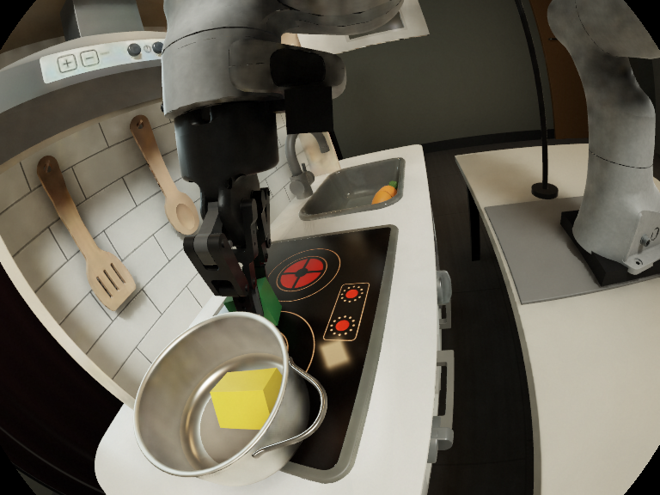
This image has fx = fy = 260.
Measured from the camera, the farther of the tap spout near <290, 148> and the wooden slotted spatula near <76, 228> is the tap spout.
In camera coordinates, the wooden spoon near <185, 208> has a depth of 27 centimetres.
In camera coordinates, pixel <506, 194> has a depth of 52 centimetres.
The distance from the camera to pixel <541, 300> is 27 centimetres.
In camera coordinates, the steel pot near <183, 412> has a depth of 16 centimetres.
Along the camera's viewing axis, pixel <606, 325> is 19 centimetres out.
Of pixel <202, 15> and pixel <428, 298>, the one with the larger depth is pixel <428, 298>.
